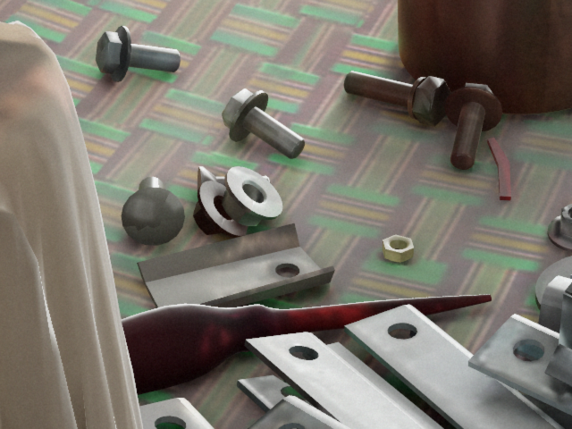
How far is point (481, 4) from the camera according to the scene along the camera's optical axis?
81.4 centimetres

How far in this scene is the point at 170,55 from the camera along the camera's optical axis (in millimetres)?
864

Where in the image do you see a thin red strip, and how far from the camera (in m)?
(505, 179), 0.805 m

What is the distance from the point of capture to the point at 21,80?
51.4 centimetres

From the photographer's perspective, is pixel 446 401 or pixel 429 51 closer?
pixel 446 401

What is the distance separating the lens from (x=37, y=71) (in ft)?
1.713

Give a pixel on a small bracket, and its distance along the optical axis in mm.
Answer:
(226, 270), 746 mm

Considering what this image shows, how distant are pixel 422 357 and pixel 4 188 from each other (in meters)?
0.238

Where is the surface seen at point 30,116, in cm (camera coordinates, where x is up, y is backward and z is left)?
(2.5, -50.1, 6.6)

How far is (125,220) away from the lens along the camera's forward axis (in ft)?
2.486

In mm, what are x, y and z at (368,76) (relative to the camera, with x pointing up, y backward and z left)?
(61, -855, -36)

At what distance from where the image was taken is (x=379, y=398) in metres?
0.658

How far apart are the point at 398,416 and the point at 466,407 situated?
0.95 inches

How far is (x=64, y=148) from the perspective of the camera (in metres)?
0.514

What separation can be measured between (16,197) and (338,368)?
0.214m

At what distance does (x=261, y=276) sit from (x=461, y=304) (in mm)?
78

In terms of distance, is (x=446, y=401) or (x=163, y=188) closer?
(x=446, y=401)

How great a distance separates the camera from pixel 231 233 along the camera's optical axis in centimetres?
76.8

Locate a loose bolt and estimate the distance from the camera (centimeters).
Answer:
[472,111], 82.5 centimeters

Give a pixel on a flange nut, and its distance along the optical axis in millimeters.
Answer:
(242, 202), 763 millimeters

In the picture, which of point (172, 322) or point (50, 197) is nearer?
point (50, 197)

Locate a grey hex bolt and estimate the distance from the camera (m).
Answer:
[241, 121], 0.821 m
